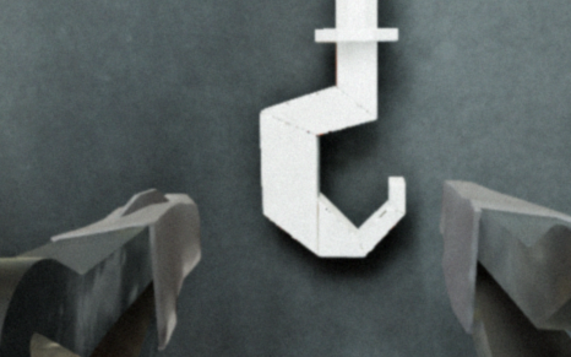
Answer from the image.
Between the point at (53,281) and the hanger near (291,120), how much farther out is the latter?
8.9 centimetres

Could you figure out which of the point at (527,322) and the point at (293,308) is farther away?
the point at (293,308)

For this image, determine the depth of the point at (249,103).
19.0 centimetres

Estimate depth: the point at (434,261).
19.1 centimetres

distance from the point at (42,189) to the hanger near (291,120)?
7.1 centimetres

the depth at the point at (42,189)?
19.5 centimetres

